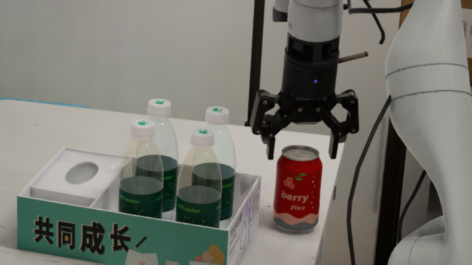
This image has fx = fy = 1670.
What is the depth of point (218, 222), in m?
2.271
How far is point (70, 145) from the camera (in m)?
2.656
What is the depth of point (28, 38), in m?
3.187
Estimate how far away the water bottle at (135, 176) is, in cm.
227.7
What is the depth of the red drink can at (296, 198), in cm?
241.9
